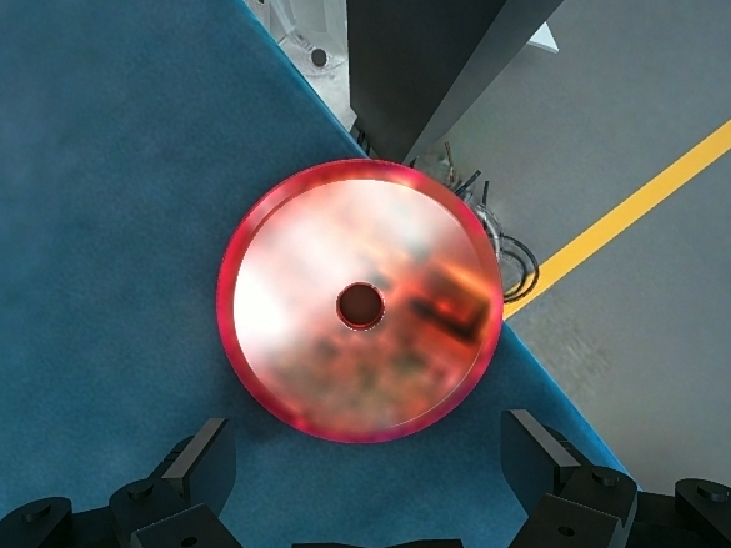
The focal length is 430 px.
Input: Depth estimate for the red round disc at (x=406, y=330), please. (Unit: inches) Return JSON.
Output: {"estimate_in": 5.8}
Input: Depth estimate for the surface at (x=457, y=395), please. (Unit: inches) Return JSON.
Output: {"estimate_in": 5.9}
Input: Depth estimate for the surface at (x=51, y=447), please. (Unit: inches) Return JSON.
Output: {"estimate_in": 6.1}
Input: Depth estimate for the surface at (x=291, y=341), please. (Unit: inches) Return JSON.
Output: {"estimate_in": 5.7}
